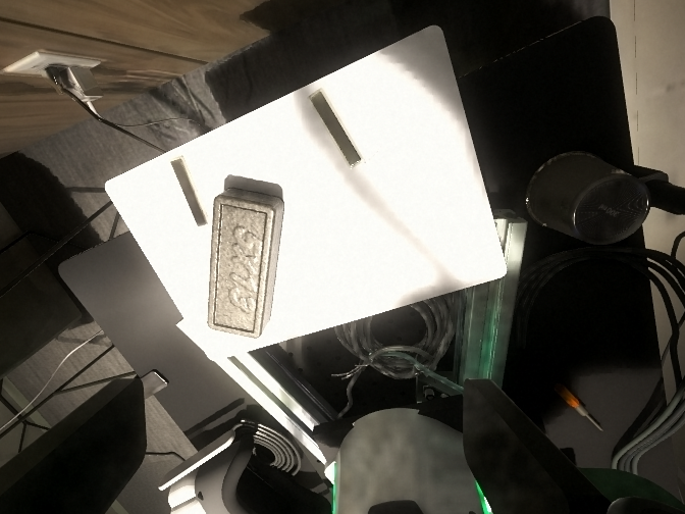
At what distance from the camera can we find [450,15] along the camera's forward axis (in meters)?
0.884

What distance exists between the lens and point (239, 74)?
97.1 centimetres

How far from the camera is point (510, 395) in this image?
414 millimetres

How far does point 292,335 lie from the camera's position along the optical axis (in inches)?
13.35

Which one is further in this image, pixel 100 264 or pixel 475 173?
pixel 100 264

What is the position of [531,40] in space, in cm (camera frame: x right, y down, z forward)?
(48.7, -56.0, 89.6)

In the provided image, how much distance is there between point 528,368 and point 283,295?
0.297 m

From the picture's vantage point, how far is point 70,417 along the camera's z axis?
0.065 m

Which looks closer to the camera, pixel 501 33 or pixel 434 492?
pixel 434 492

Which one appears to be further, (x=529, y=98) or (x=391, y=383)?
(x=391, y=383)

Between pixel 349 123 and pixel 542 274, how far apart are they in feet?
0.809

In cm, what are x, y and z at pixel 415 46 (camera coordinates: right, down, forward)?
(5.0, -14.7, 23.9)

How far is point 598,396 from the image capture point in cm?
41.8

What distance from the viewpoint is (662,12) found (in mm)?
855

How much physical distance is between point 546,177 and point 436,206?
0.353ft

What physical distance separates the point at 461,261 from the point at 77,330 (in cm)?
168.6

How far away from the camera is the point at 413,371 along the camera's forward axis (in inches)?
14.65
